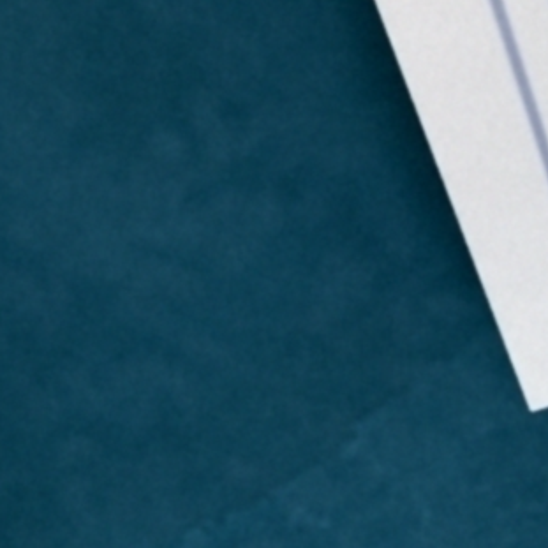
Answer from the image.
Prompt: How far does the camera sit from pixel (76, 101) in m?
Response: 0.230

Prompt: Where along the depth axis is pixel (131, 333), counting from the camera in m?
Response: 0.257

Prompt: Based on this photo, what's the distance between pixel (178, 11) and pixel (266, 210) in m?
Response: 0.046

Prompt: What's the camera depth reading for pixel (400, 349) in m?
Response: 0.260

